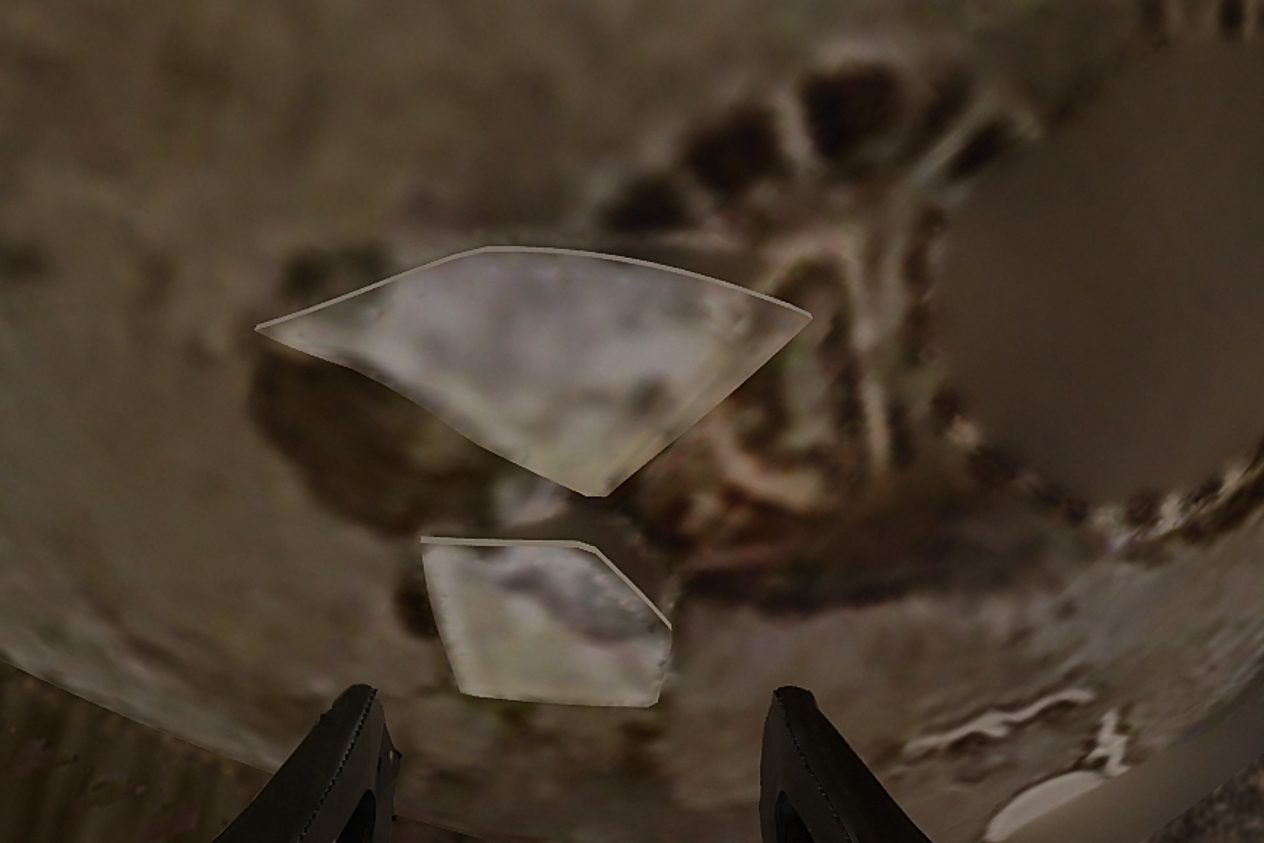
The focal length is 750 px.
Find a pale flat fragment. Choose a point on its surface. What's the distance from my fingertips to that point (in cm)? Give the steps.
Where the fingertips would meet: at (575, 718), depth ≈ 10.2 cm
Pale flat fragment: at (580, 619), depth ≈ 10.5 cm
Forward = object depth - fingertip depth = 10.5 - 10.2 = 0.3 cm
Right of the fingertips ≈ 0.1 cm
Down from the fingertips ≈ -1.4 cm
Straight-line distance = sqrt(forward^2 + right^2 + down^2) = sqrt(0.3^2 + 0.1^2 + (-1.4)^2) = 1.4 cm
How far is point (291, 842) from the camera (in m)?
0.066
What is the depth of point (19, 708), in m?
0.109
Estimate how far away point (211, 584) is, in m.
0.102
